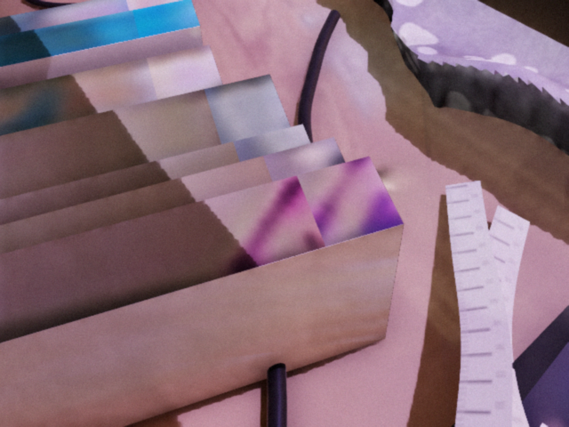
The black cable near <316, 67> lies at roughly two hundred ninety-six millimetres from the camera.
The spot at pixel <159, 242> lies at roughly one hundred sixty-three millimetres from the camera.
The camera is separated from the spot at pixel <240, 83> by two hundred five millimetres.
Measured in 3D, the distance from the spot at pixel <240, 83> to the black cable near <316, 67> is ninety-nine millimetres.
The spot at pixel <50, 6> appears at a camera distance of three hundred forty-one millimetres.
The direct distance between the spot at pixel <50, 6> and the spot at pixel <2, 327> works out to two hundred forty-three millimetres.
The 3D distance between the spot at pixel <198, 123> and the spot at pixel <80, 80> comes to forty-six millimetres.
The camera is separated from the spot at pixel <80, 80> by two hundred ten millimetres.
